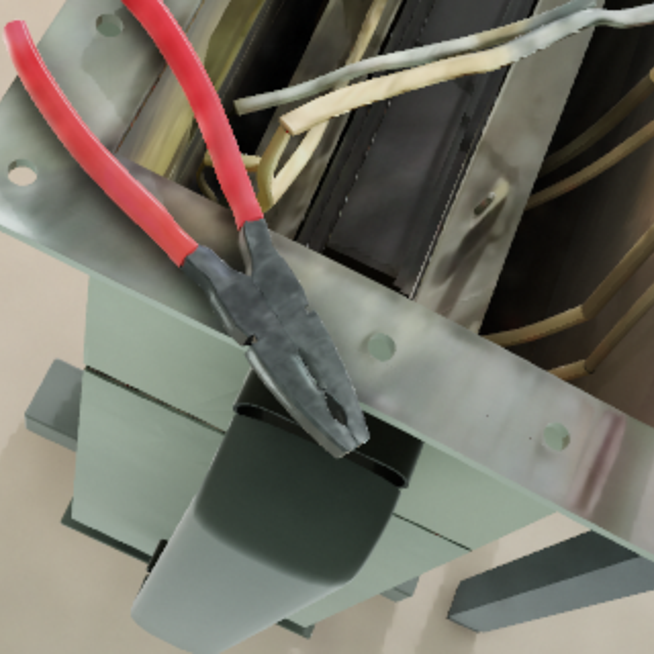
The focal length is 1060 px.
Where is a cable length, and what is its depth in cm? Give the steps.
Location: (469, 45)
Edges: (280, 95), (596, 5)
Size in pixels = √((596 − 280)² + (95 − 5)²) = 329 px
Real size ≈ 17.8 cm
Depth = focal length × real size / size in pixels = 1060 × 17.8 / 329 = 57.3 cm
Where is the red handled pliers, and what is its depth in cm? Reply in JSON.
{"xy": [285, 321], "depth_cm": 39.5}
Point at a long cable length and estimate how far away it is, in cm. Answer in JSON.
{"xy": [381, 86], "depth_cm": 52.7}
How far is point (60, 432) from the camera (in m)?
1.124
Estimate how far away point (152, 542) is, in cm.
102.8
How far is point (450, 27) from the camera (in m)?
0.656
